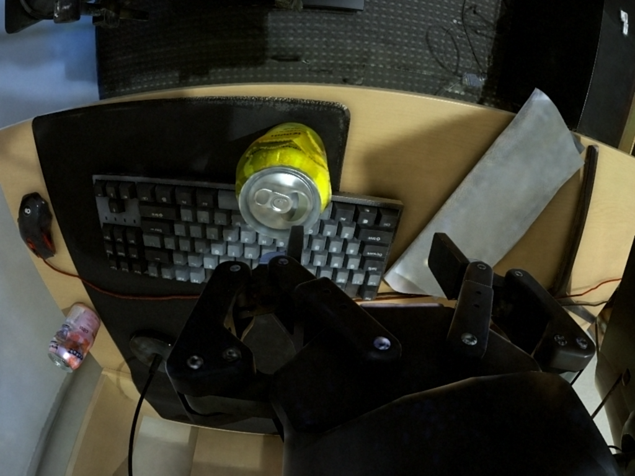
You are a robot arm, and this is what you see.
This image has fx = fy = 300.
Operator: Quick one: how much further out is the pink soda can at column 74, row 352 than the black computer mouse at column 32, row 207? Use a full sentence.
Robot: Relative to the black computer mouse at column 32, row 207, the pink soda can at column 74, row 352 is further back by 6.9 centimeters.
Operator: The yellow soda can at column 291, row 165 is how far from the camera? Use a full sentence.
Robot: Along the camera's viewing axis, the yellow soda can at column 291, row 165 is 18.2 centimeters out.
Operator: camera to the surface at column 423, row 70 longer than camera to the white folded sheet at column 524, row 150? (yes/no)
Robot: yes
Operator: Please report the distance between the lens and the surface at column 41, row 255. Use a full sentence.
Robot: The depth of the surface at column 41, row 255 is 34.0 centimeters.
Operator: does the surface at column 186, row 383 sit further than 3 centimeters away from the lens
(yes/no)
Robot: yes
Operator: How far is the surface at column 226, row 39 from me, looking through this camera? Use a full sentence.
Robot: The z-distance from the camera to the surface at column 226, row 39 is 83.4 centimeters.
Operator: Give me the range from the camera to the surface at column 30, row 423. Use a full sentence.
Robot: The image puts the surface at column 30, row 423 at a depth of 49.6 centimeters.
Operator: How far is the surface at column 185, row 401 from me, looking through this camera? Use a full sentence.
Robot: From where the picture was taken, the surface at column 185, row 401 is about 7.4 centimeters away.
